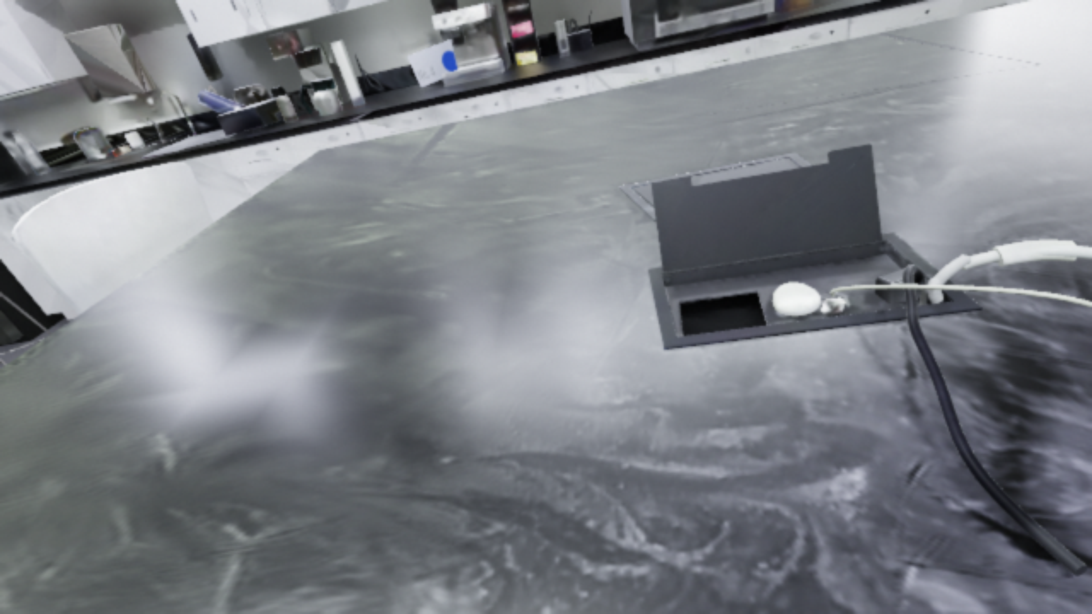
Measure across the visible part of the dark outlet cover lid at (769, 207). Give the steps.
Physical size ≈ 19.6 cm
Edge pixels: (657, 223), (876, 192)
Size in the image = sqrt((876 - 657)^2 + (223 - 192)^2) = 221 px
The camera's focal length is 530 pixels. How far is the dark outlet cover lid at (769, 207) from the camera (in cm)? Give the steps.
Depth = focal length * physical size / size in the image = 530 * 19.6 / 221 = 47.0 cm
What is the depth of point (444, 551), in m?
0.306
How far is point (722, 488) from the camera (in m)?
0.303
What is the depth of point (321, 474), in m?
0.380
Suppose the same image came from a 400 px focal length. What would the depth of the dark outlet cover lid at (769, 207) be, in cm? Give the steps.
Depth = focal length * physical size / size in the image = 400 * 19.6 / 221 = 35.5 cm
